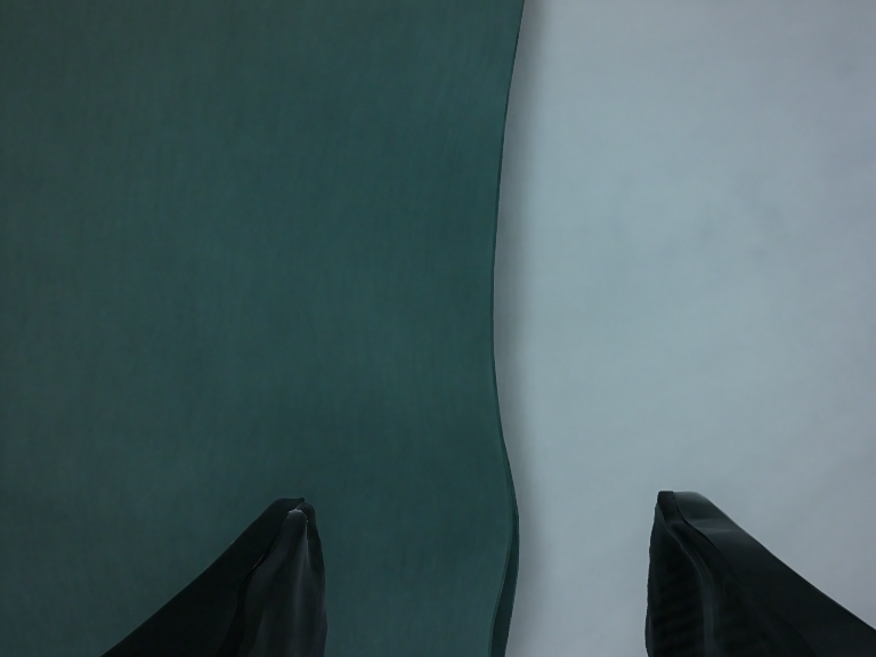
Q1. What's the remaining forward stroke to the surface at [489, 169]?
(A) 24 millimetres (B) 160 millimetres (C) 45 millimetres (D) 85 millimetres
A1. C

Q2. How far would my fingertips travel in a straight line to get to the surface at [600, 414]?
(A) 54 millimetres (B) 115 millimetres (C) 25 millimetres
A2. A

Q3. Is the gripper pointing at the surface at [489, 169] tightly enough, meaning within 30 millimetres?
(A) Yes (B) No
A3. B

Q4. Please report the distance between the lens and the surface at [524, 627].
(A) 55 millimetres (B) 173 millimetres (C) 31 millimetres (D) 98 millimetres
A4. B

